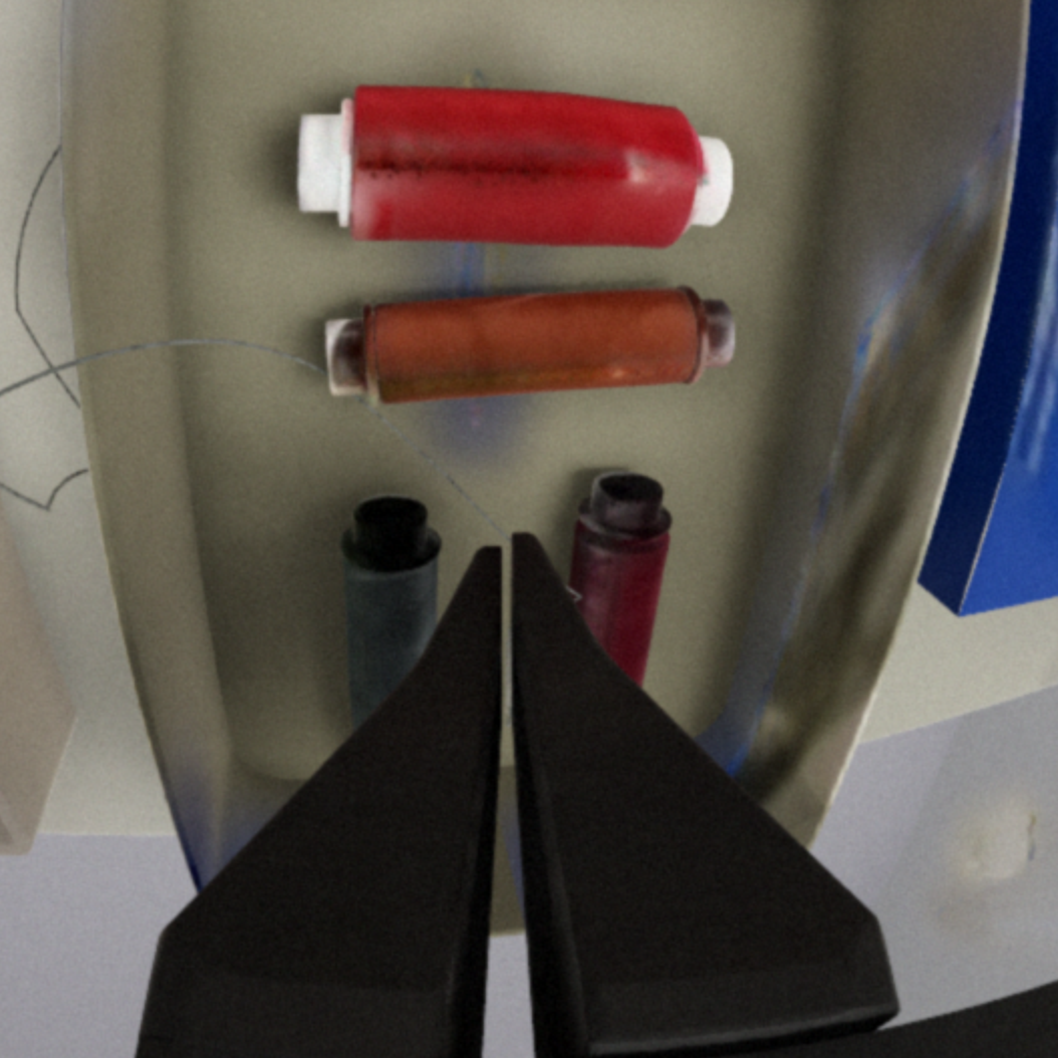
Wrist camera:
What's the camera's distance to the large red thread spool at pixel column 510, row 161? Answer: ~3.7 inches
Width across the brown thread spool at pixel column 508, row 348, please. Answer: ~0.6 inches
How much length does the brown thread spool at pixel column 508, row 348 have? Answer: ~2.4 inches
How far does the brown thread spool at pixel column 508, row 348 lie from the point of view of this shot? Answer: ~4.4 inches
